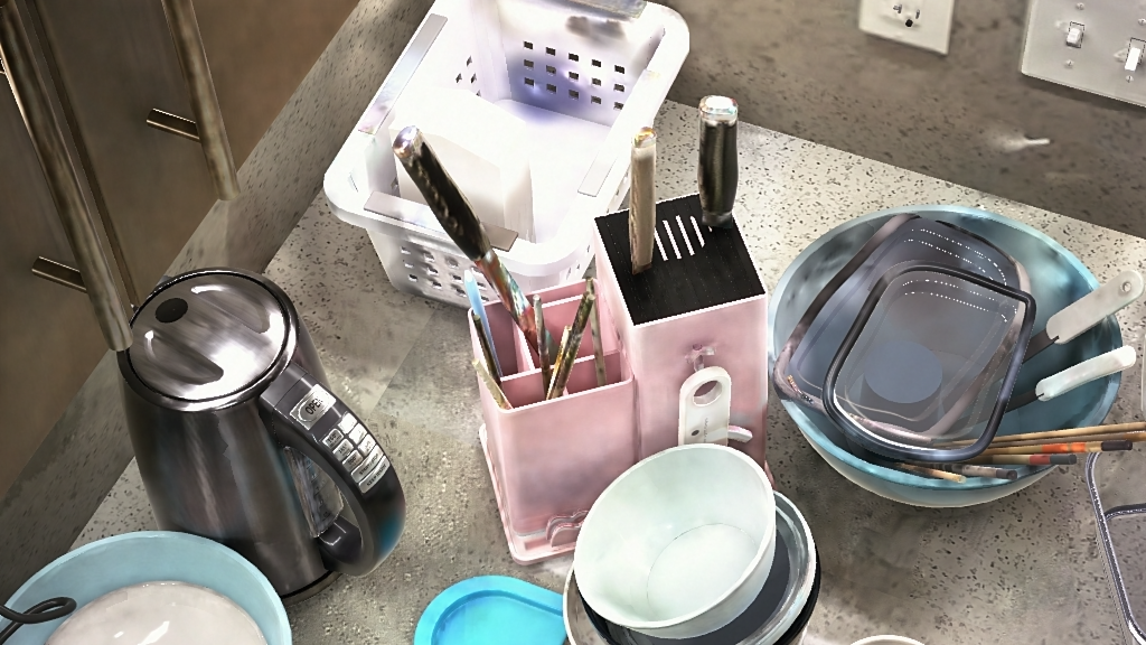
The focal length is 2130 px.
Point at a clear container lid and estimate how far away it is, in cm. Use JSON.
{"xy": [932, 372], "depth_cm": 154.8}
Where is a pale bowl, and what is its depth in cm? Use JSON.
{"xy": [695, 526], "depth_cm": 153.3}
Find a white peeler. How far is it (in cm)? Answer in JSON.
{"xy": [701, 416], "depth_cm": 150.6}
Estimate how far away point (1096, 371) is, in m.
1.539
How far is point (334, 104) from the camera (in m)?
1.806
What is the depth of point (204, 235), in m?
1.666
